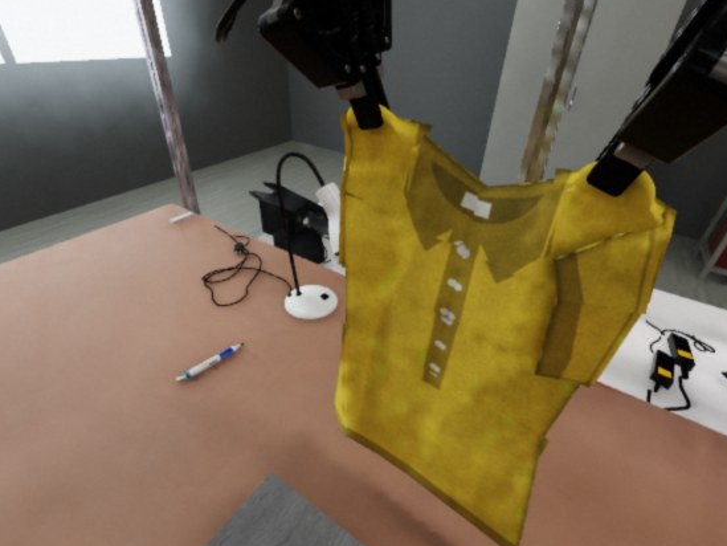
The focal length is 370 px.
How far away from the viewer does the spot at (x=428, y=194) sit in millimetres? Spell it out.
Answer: three hundred thirteen millimetres
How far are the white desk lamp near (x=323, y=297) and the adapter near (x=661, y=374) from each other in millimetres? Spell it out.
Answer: eight hundred seventy-three millimetres
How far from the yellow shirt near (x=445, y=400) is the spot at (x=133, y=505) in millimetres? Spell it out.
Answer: five hundred twenty-eight millimetres
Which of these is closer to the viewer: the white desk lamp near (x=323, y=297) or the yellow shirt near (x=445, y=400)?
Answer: the yellow shirt
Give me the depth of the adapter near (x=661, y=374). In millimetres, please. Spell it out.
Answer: nine hundred five millimetres
